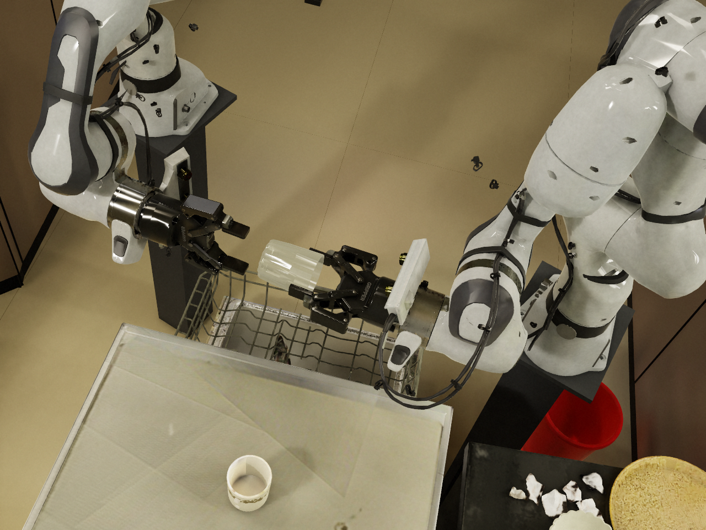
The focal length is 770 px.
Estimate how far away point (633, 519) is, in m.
1.246
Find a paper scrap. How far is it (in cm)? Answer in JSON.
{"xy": [549, 501], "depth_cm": 124.3}
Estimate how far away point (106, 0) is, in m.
1.021
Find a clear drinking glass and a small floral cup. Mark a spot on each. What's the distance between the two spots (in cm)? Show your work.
Clear drinking glass: pixel (272, 268), depth ≈ 115.2 cm
Small floral cup: pixel (244, 488), depth ≈ 119.7 cm
Difference in the image plane ≈ 34.3 cm
Depth difference = 119.7 − 115.2 = 4.5 cm
Total distance = √(difference in the image plane² + depth difference²) = √(34.3² + 4.5²) = 34.6 cm
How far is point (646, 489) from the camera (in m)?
1.279
